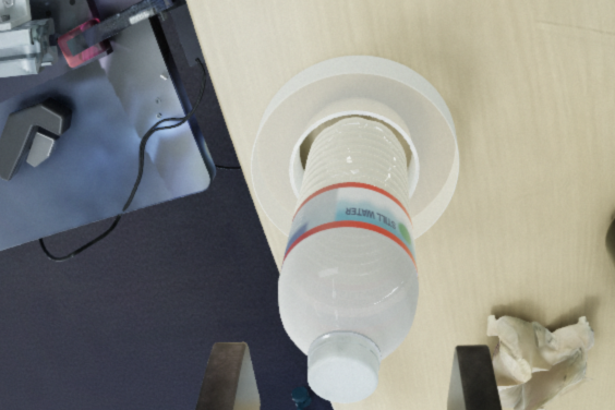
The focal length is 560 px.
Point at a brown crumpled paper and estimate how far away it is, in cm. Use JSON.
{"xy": [520, 362], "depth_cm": 40.7}
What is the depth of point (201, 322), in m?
1.57
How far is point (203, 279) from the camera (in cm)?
147.5
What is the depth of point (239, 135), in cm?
35.5
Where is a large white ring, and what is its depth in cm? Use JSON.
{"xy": [349, 74], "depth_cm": 30.1}
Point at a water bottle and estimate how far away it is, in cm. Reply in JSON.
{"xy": [342, 276], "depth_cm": 21.9}
